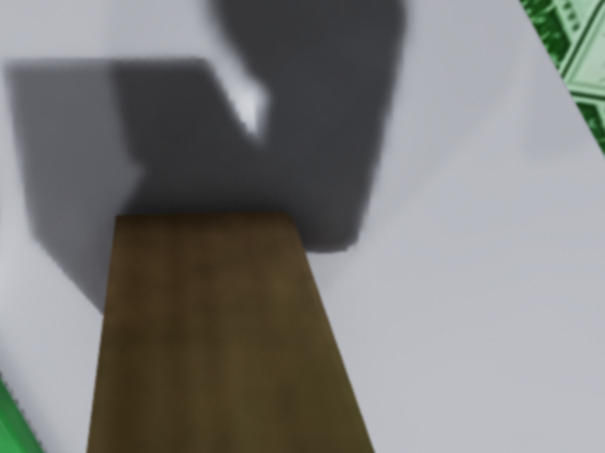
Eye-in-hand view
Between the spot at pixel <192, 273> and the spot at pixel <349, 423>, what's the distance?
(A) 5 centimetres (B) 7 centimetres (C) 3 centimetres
(A)
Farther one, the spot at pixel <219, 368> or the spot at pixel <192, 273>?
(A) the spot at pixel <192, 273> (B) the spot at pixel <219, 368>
(A)
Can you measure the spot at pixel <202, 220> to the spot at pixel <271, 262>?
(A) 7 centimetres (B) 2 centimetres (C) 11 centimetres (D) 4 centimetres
(B)
